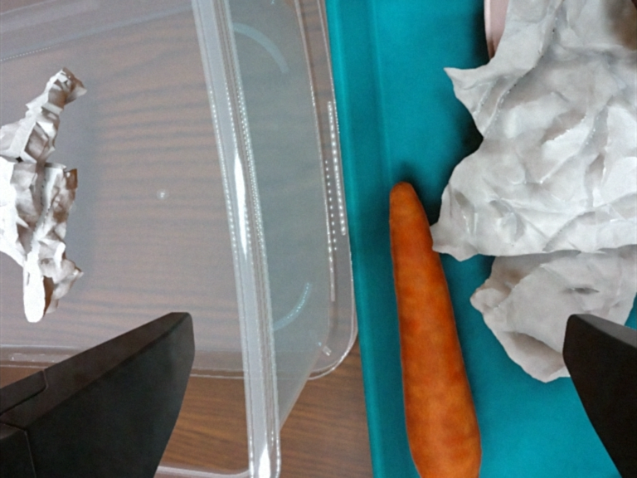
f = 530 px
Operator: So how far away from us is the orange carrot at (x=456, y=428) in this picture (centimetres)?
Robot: Somewhere near 20.5 centimetres.
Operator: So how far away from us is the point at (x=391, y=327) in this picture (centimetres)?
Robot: Somewhere near 23.2 centimetres.
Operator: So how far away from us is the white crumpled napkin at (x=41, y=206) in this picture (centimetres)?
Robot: Somewhere near 24.4 centimetres.
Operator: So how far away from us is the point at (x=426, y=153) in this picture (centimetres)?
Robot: Somewhere near 21.7 centimetres.
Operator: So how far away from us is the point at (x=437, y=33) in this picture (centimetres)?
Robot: Somewhere near 20.8 centimetres.
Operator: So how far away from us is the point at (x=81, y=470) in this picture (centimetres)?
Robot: Somewhere near 7.0 centimetres.
